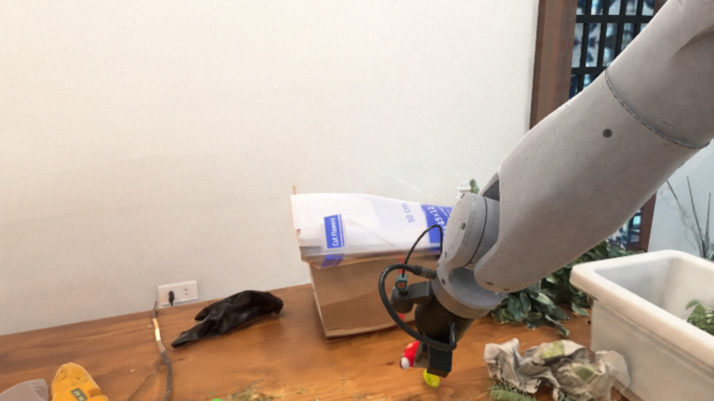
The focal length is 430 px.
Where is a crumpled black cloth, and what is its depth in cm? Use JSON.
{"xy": [218, 313], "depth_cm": 81.3}
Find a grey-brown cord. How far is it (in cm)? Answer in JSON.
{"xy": [153, 316], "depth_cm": 85.8}
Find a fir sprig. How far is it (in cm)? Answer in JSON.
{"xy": [509, 394], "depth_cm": 58.8}
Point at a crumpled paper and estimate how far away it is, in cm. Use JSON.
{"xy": [574, 360], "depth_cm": 60.3}
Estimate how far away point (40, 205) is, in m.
1.33
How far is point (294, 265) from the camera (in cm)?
162.9
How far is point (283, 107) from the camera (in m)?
1.47
